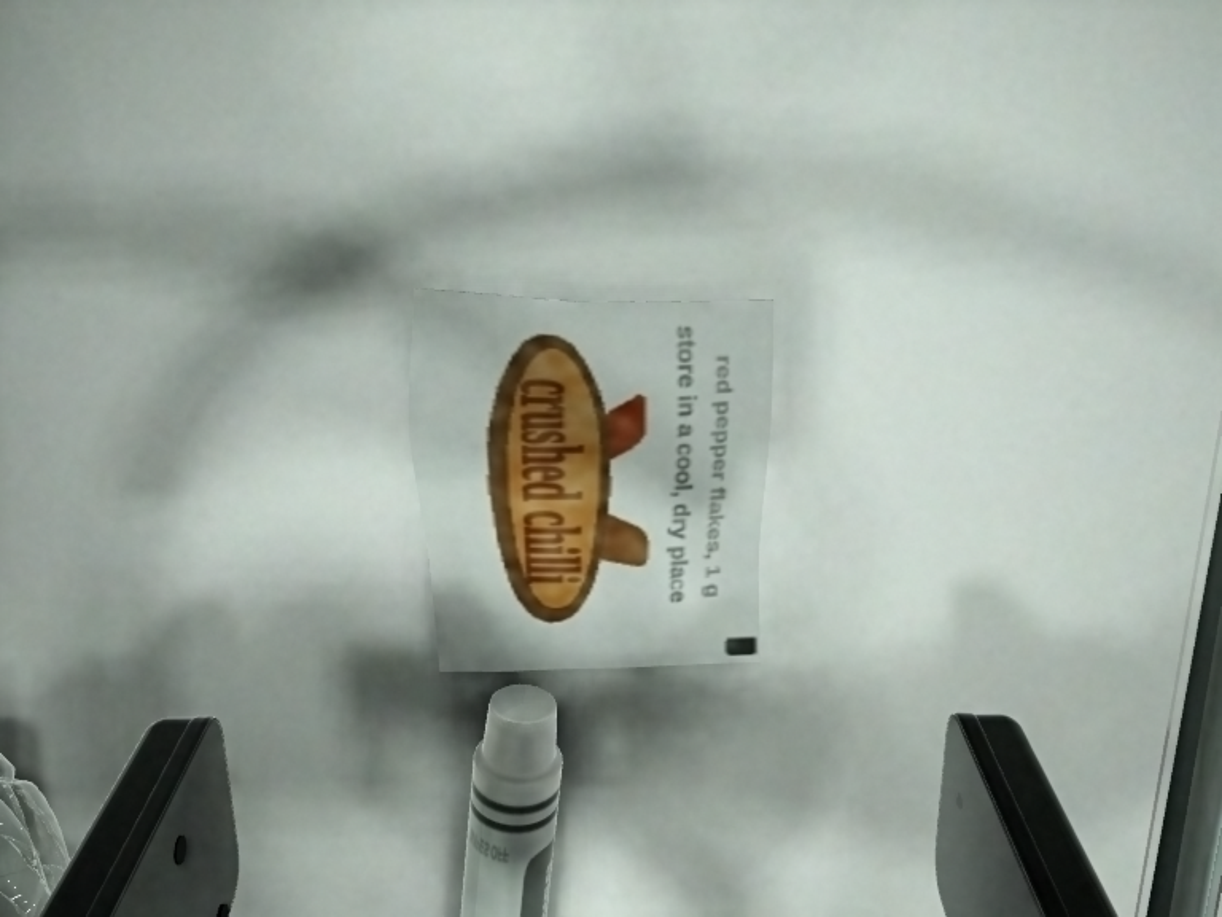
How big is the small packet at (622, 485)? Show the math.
Actual span ≈ 5.1 cm
Endpoints: (415, 479), (763, 490)
Apparent span = √((763 - 415)² + (490 - 479)²) = 348 px
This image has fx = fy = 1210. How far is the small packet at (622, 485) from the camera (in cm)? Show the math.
Distance from the camera = focal length · actual span / apparent span = 1210 · 5.1 / 348 = 17.7 cm
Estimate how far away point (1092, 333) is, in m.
0.169
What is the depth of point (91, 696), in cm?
19.4
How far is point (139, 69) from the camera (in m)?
0.154
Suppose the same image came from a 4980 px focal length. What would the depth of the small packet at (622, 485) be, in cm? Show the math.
Distance from the camera = focal length · actual span / apparent span = 4980 · 5.1 / 348 = 73.0 cm
